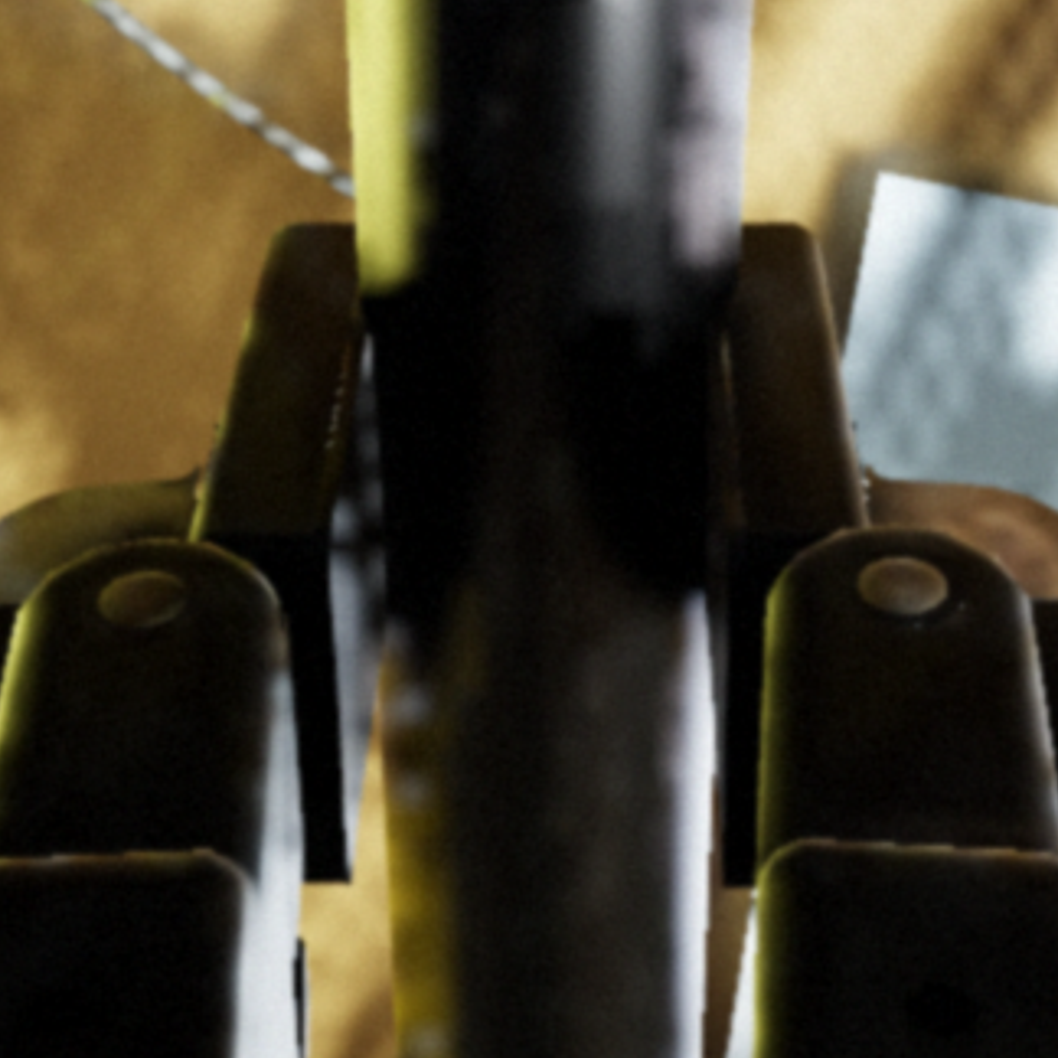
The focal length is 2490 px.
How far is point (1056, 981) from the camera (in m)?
0.083
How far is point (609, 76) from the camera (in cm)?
12.6
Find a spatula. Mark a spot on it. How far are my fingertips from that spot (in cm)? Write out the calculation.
Where the fingertips would meet: at (543, 356), depth ≈ 15.7 cm
Spatula: at (501, 37), depth ≈ 12.3 cm
Ahead = object depth - fingertip depth = 12.3 - 15.7 = -3.4 cm
Right of the fingertips ≈ -0.1 cm
Down from the fingertips ≈ -1.8 cm
Straight-line distance = sqrt(ahead^2 + right^2 + down^2) = sqrt((-3.4)^2 + (-0.1)^2 + (-1.8)^2) = 3.8 cm
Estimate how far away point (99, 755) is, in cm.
10.1
